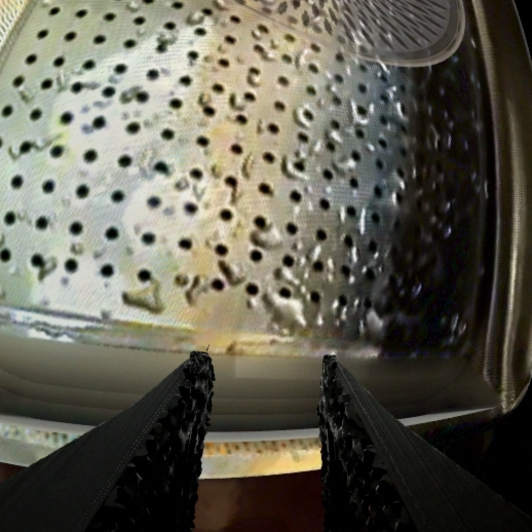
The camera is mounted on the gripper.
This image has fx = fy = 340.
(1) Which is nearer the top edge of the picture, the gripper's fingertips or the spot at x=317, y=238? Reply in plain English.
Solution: The spot at x=317, y=238 is nearer the top of the picture than the gripper's fingertips.
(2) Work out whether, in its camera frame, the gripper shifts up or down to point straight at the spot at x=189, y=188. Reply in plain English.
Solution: For the jaws to point directly at the spot at x=189, y=188, the camera frame direction is up.
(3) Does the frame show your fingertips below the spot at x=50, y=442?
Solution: Nope.
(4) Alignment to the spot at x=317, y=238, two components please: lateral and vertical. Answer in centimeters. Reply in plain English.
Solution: The gripper is lined up with the spot at x=317, y=238 once it moves 2.2 cm right and 1.0 cm up.
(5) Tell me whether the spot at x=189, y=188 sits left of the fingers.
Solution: yep
